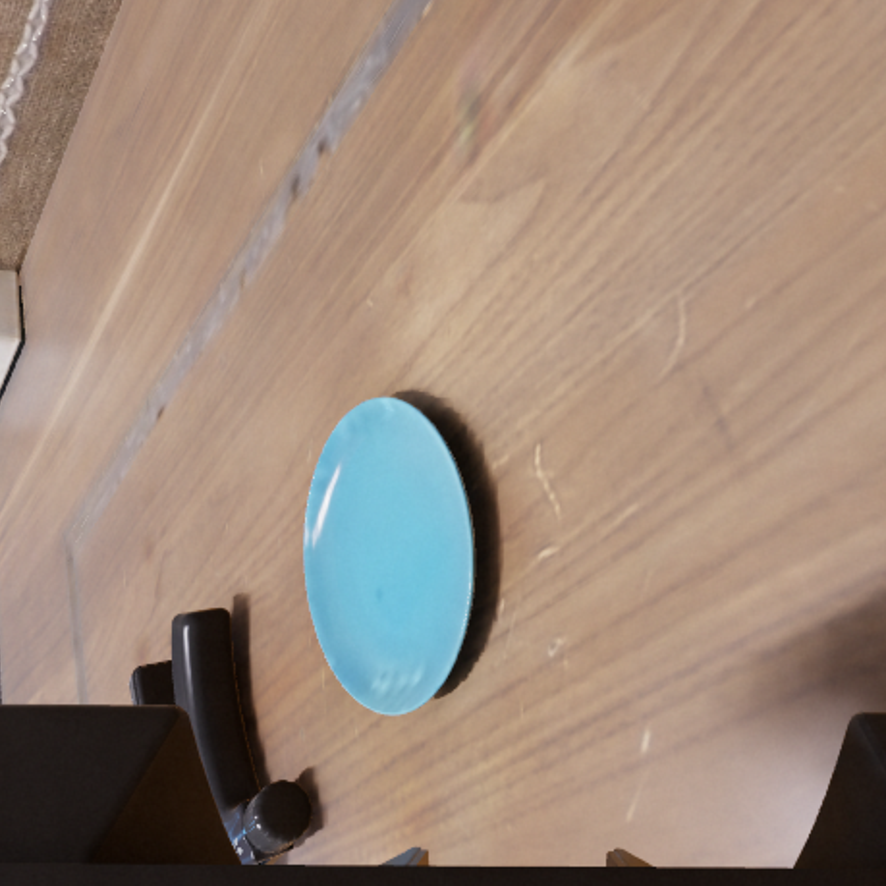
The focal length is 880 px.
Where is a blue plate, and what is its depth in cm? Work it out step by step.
Position in the image: (369, 541)
Edge pixels: (388, 398), (388, 714)
Apparent span = 714 - 398 = 316 px
Physical span ≈ 9.9 cm
Depth = focal length * physical span / apparent span = 880 * 9.9 / 316 = 27.6 cm
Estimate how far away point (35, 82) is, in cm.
58.2
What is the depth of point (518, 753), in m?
0.241
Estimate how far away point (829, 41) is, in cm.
18.1
